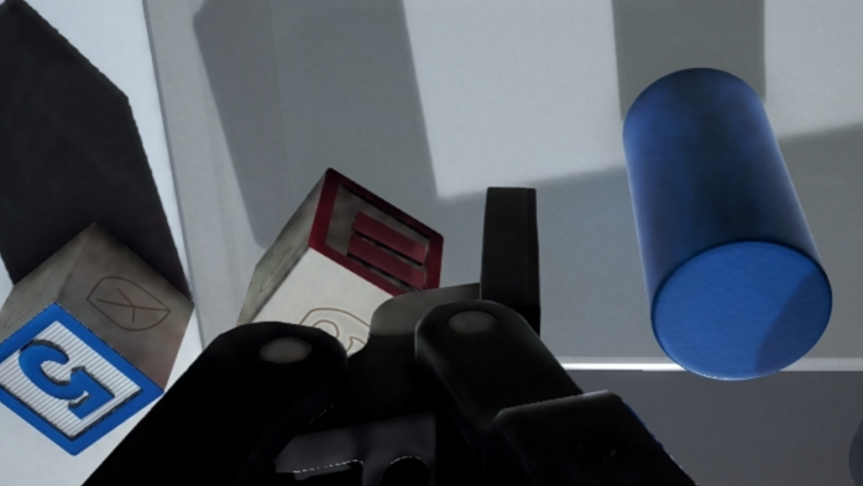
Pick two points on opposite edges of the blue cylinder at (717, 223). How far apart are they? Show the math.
Actual span ≈ 2.9 cm
Edges: (640, 252), (797, 195)
Span in the image = √((797 − 640)² + (252 − 195)²) = 167 px
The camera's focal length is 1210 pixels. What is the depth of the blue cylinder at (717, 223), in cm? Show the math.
Distance from the camera = focal length × actual span ÷ span in the image = 1210 × 2.9 ÷ 167 = 21.0 cm
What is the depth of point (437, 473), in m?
0.12
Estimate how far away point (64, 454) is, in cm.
30.1
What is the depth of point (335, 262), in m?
0.23
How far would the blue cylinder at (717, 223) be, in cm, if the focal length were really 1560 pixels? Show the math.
Distance from the camera = focal length × actual span ÷ span in the image = 1560 × 2.9 ÷ 167 = 27.1 cm
